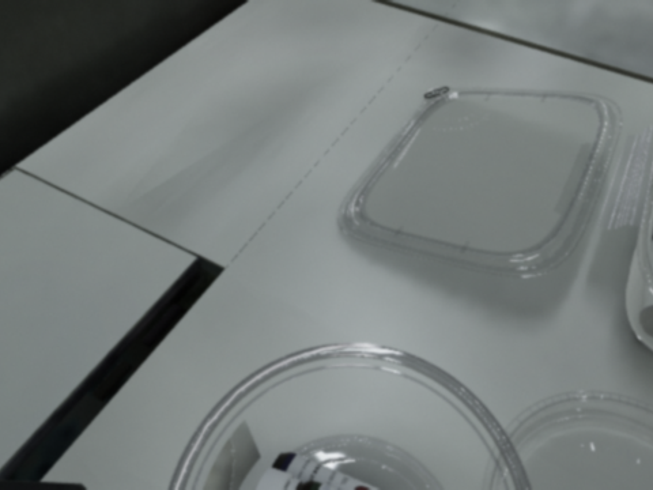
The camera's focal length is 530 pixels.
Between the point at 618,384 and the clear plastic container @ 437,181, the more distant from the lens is the clear plastic container @ 437,181.
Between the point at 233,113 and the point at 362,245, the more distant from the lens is the point at 233,113.
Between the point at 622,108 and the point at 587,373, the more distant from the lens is the point at 622,108.
